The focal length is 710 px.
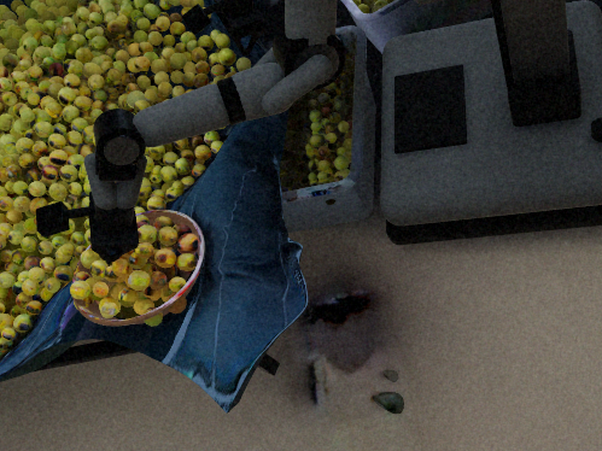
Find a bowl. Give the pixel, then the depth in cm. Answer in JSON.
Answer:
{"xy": [85, 309], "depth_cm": 118.6}

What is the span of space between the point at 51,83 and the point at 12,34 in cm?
30.4

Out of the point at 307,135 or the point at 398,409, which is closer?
the point at 398,409

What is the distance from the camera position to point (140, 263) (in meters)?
1.169

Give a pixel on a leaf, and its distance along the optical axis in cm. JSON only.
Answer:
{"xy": [390, 402], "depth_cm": 143.5}

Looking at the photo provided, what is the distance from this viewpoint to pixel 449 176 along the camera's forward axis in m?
1.398

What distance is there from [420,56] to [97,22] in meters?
0.757

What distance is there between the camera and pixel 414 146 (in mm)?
1450

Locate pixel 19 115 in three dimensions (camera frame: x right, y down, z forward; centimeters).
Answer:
(-59.1, -23.2, 149.9)

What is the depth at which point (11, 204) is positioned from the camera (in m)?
1.389

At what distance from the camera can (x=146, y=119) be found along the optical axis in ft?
3.106

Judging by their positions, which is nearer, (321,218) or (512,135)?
(512,135)

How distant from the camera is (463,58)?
1511 millimetres

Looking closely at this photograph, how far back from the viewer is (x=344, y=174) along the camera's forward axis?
1.491 m

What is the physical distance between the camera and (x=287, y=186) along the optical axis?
5.136ft

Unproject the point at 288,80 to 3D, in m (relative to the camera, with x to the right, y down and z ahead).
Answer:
(-0.016, -0.193, 0.938)

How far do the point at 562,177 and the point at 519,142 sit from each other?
114 millimetres

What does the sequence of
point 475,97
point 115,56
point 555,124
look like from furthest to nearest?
point 115,56, point 475,97, point 555,124

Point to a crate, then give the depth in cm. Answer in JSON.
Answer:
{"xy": [315, 212], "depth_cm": 159.0}

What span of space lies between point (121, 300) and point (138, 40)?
2.274ft
